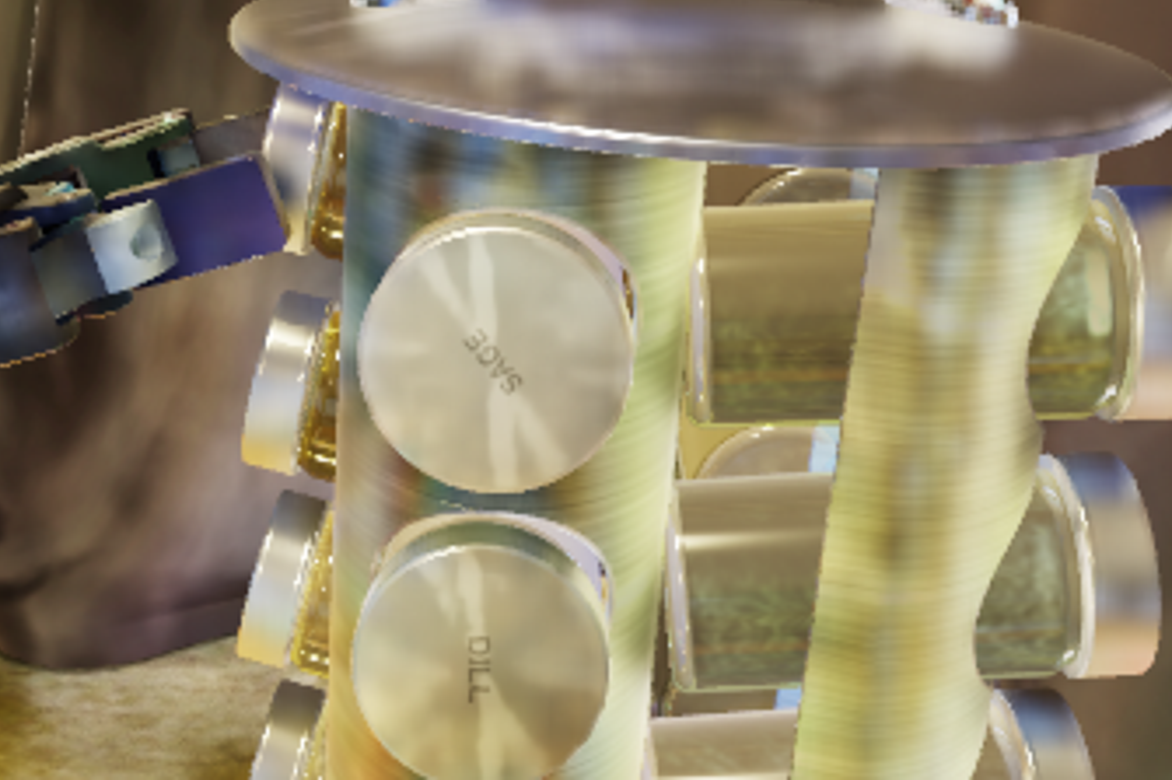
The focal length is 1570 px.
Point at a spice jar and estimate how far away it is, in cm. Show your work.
Location: (1072, 529)
Edge pixels: (1067, 451), (1067, 678)
Size in the image = 678 - 451 = 227 px
Physical size ≈ 4.5 cm
Distance from the camera = focal length · physical size / size in the image = 1570 · 4.5 / 227 = 31.1 cm
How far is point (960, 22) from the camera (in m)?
0.310
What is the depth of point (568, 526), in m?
0.285
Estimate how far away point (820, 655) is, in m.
0.294
